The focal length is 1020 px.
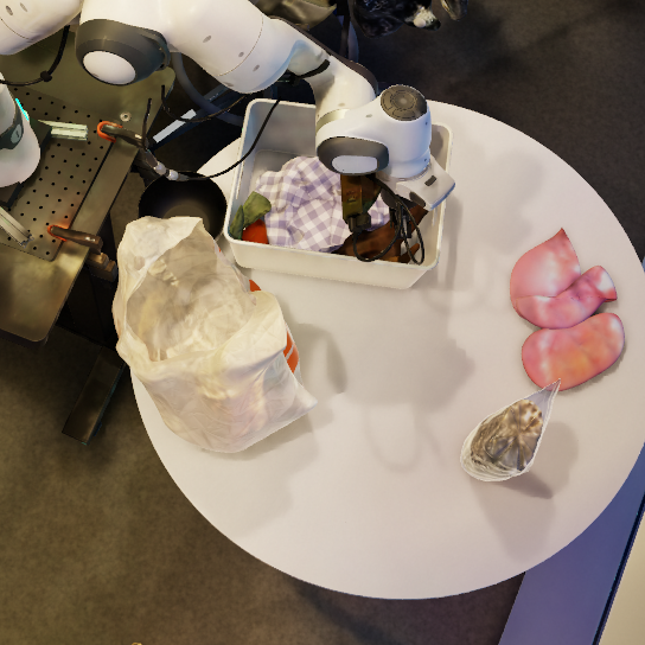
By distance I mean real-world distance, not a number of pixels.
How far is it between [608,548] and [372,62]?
1.515m

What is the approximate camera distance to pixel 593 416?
1.869m

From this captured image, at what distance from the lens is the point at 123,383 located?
261.1 centimetres

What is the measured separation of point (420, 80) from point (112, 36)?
180.5cm

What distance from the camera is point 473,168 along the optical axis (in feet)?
6.677

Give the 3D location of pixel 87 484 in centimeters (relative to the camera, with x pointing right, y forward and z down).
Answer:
(-58.4, 251.5, 40.2)

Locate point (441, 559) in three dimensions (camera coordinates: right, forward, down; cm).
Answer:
(20.7, 176.4, 41.1)

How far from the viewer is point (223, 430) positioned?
1.691 meters

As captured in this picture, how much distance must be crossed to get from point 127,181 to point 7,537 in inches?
39.49

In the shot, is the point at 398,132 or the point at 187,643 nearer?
the point at 398,132

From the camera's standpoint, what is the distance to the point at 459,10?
209.1cm

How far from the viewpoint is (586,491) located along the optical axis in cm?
182.0

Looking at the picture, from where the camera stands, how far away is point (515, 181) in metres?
2.030

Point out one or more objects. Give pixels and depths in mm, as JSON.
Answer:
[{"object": "white plastic bag", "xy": [241, 385], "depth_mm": 1612}]

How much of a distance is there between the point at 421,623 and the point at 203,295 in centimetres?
105.9

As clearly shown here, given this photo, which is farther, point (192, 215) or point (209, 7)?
point (192, 215)

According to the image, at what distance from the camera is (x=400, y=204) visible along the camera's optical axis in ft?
5.437

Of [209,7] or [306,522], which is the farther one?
[306,522]
